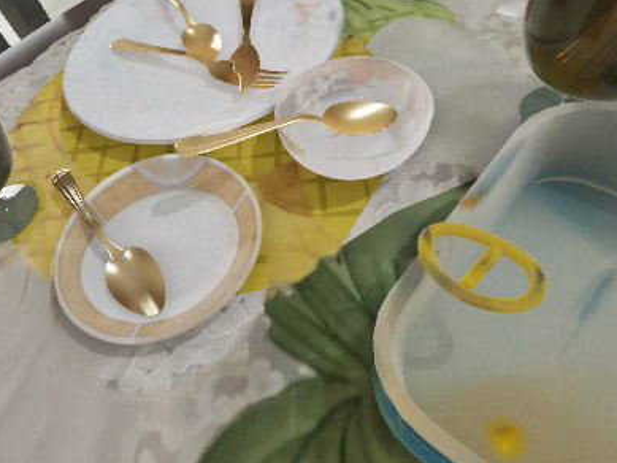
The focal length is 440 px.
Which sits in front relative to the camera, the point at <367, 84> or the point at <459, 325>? the point at <459, 325>
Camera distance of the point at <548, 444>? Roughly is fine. 0.21 m
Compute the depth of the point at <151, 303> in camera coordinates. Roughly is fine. 0.26 m
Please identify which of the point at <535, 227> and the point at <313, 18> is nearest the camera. the point at <535, 227>
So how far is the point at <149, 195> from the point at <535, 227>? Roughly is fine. 0.24 m
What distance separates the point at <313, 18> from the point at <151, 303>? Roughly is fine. 0.29 m
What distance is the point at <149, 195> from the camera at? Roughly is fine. 0.31 m
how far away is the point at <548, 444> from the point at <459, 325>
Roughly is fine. 0.06 m
